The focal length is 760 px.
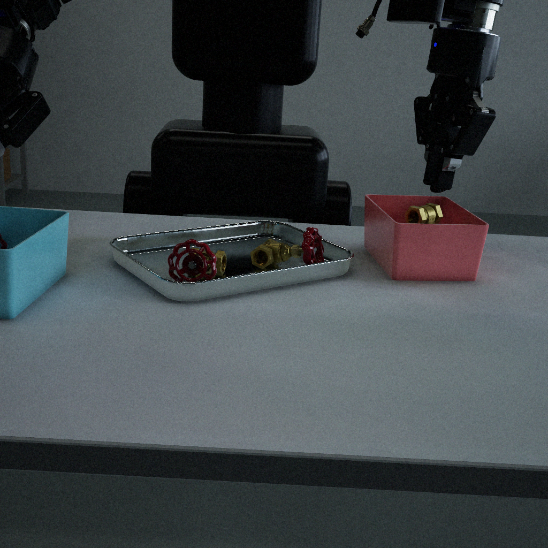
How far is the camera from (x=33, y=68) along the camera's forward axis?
84.4 cm

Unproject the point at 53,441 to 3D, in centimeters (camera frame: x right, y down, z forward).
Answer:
(-13.9, 10.6, 48.1)

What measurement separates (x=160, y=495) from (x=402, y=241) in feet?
1.20

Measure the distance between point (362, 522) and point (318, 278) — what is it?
25.9 centimetres

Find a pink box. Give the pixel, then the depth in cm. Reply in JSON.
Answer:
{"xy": [416, 258], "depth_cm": 81.2}

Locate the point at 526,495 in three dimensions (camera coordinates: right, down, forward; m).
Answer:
(0.162, 0.142, 0.487)

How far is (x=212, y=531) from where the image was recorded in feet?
2.63

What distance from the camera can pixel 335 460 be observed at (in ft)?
1.58

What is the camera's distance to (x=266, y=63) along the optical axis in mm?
1080

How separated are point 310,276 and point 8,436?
38.8 cm

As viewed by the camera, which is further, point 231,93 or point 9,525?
point 231,93

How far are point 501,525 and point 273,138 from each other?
0.62m

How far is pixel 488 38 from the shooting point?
81.1cm

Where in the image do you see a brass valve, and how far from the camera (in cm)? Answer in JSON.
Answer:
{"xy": [272, 247], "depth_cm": 82.3}

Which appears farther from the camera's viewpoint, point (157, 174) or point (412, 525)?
point (157, 174)

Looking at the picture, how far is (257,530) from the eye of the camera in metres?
0.80

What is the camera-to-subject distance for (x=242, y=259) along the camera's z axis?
855 mm

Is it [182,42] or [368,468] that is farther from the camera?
[182,42]

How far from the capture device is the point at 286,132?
115.6 centimetres
